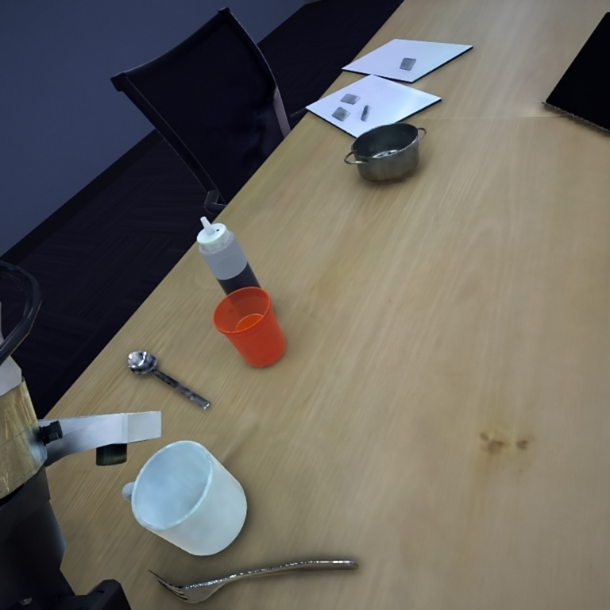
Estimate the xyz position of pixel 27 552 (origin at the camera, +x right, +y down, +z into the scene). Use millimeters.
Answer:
(-141, 125, 216)

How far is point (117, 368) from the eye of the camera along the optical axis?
642 mm

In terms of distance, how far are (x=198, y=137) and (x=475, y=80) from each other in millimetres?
670

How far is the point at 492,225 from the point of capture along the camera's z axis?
2.005 ft

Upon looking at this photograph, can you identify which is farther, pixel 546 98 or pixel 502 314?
pixel 546 98

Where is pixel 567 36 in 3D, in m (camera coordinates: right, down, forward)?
(0.588, -0.602, 0.957)

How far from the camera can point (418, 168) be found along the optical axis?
77.0 cm

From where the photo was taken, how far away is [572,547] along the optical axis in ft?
1.099

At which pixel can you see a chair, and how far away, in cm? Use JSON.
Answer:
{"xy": [228, 75], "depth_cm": 116.6}

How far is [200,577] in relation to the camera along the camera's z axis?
403 mm

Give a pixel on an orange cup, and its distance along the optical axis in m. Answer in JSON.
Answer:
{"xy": [260, 352], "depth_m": 0.533}

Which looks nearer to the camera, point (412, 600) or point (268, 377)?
point (412, 600)

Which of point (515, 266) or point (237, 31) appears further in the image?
point (237, 31)

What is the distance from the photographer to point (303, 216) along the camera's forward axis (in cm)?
77.5

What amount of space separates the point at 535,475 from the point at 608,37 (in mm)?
730

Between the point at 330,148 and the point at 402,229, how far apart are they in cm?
36.0

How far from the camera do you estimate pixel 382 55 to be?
120.8 centimetres

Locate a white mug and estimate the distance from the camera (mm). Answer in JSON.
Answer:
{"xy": [206, 519], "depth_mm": 368}

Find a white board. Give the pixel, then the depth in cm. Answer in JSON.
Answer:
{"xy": [410, 53], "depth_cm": 115.6}

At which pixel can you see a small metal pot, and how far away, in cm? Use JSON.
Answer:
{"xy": [391, 171], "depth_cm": 74.2}

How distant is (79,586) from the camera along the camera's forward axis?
0.432 metres

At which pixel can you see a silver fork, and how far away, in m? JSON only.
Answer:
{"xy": [189, 595], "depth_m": 0.382}

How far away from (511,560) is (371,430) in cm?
16.3
